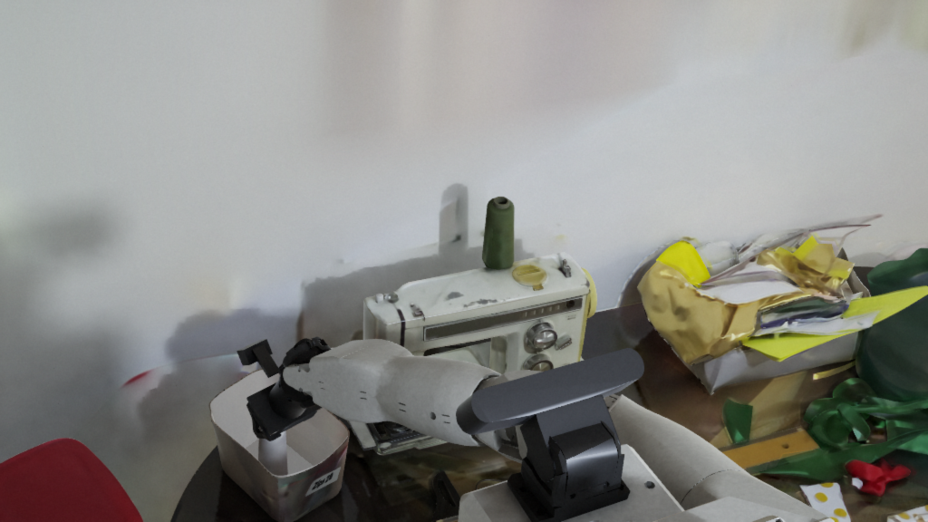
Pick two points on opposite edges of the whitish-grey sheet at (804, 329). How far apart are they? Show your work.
True size ≈ 19.6 cm
Edges: (754, 335), (873, 321)
Size in pixels = sqrt((873 - 754)^2 + (335 - 321)^2) = 120 px
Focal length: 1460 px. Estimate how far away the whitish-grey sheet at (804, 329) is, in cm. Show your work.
Depth = focal length * true size / size in pixels = 1460 * 19.6 / 120 = 238.5 cm
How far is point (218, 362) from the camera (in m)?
2.395
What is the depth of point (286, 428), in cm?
213.9
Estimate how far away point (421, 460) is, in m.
2.315
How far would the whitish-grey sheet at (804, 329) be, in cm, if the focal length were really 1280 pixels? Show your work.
Depth = focal length * true size / size in pixels = 1280 * 19.6 / 120 = 209.1 cm
